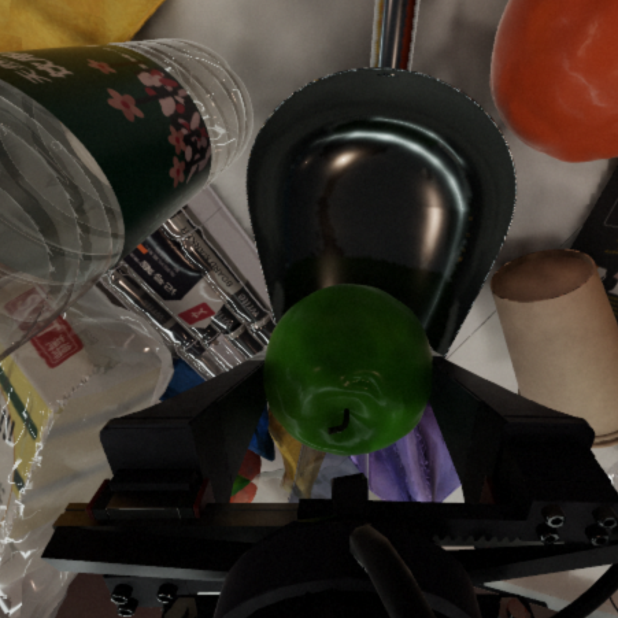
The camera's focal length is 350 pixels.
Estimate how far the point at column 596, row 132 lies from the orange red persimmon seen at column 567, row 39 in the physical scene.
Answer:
Close to 31 mm.
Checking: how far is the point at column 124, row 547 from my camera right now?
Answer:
About 114 mm from the camera.
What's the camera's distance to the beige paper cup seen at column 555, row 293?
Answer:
167 mm from the camera.
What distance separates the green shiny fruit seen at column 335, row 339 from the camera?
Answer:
The camera is 142 mm from the green shiny fruit seen at column 335, row 339.
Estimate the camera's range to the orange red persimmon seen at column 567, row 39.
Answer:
Approximately 84 mm.
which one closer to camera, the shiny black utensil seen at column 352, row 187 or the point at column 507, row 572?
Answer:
Closer: the point at column 507, row 572
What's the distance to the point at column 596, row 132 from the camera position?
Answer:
It's 96 mm away.
